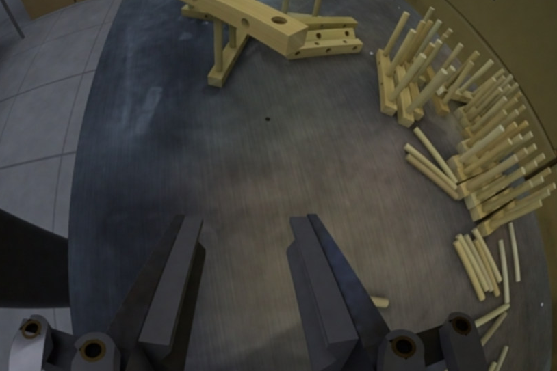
[request] Nearest to the fingers out of the peg rack at pixel [482, 208] and point [509, 226]?
[reply] the peg rack at pixel [482, 208]
[request] Nearest to the fingers out of the loose dowel at pixel [430, 175] and the pale wooden holed bar at pixel [311, 35]?
[reply] the loose dowel
[request] Nearest to the fingers out of point [162, 20] and point [105, 277]?
[reply] point [105, 277]
